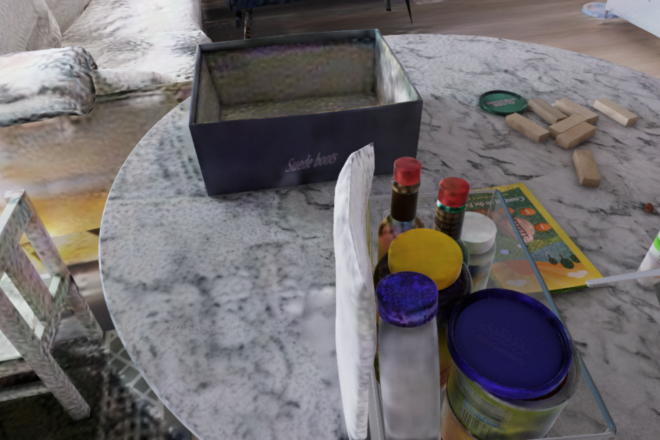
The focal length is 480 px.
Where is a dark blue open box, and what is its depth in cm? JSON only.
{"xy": [327, 85], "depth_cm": 88.1}
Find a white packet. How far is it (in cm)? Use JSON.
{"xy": [352, 231], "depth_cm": 27.8}
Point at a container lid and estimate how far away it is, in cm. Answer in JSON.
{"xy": [514, 347], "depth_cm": 33.6}
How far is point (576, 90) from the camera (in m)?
0.91
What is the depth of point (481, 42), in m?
1.09
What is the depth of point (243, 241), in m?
0.61
